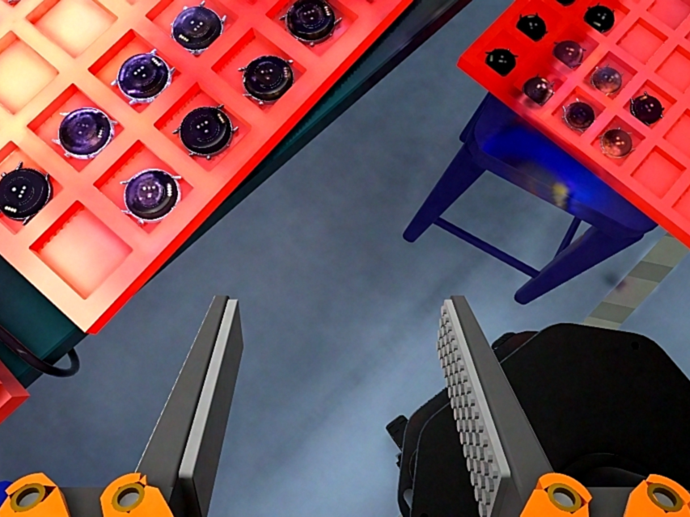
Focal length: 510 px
1. how far away is the spot at [582, 256] from the camera in this shot
86.4 cm
2. How much distance separates the camera from the spot at [499, 35]?
77.1 cm
3. Tell me the distance between the camera and the spot at [376, 42].
45.9 cm
4. Distance between the blue stool at [497, 144] and the spot at [90, 304] please
58.6 cm
5. Measure the straight-line distance from the spot at [582, 256] to the spot at [664, 398].
24.4 cm
6. How far apart, point to point, are the spot at [186, 415] and the spot at [499, 35]?
79.7 cm
